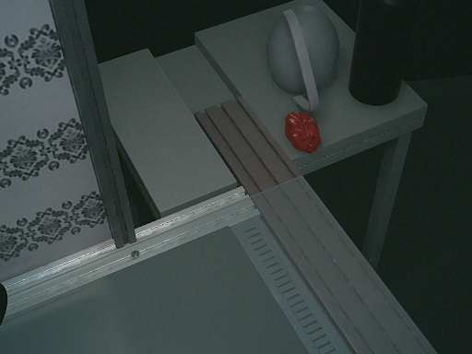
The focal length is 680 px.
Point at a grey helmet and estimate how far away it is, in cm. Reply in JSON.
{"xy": [313, 45], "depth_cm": 107.9}
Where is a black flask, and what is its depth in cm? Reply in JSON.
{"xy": [383, 29], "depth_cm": 102.0}
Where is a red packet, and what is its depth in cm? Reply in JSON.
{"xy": [296, 131], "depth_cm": 105.7}
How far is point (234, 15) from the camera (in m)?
1.962
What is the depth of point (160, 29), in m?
1.967
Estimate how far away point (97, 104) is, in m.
0.758
